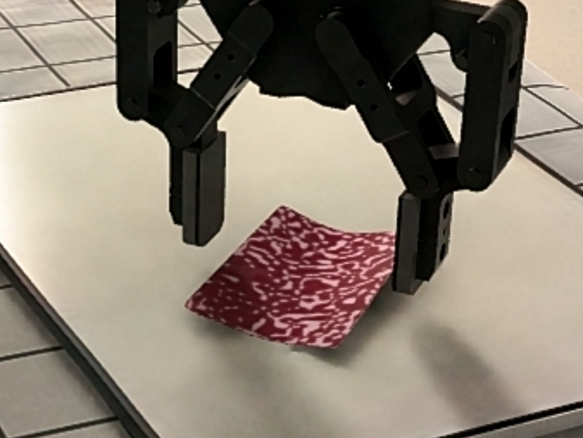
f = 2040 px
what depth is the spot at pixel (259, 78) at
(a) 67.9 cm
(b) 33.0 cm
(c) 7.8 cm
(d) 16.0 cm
a

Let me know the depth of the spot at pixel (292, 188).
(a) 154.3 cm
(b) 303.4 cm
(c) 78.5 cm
c

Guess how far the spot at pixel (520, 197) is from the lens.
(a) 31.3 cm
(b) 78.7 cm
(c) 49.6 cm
b

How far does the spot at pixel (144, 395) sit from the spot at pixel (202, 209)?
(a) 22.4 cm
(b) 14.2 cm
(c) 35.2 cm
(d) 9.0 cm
d

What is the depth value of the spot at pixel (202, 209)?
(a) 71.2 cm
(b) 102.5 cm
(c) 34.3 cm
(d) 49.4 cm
a

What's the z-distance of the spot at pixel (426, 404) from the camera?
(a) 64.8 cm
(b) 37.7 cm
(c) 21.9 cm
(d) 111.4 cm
a

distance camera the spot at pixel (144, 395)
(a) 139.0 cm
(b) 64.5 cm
b

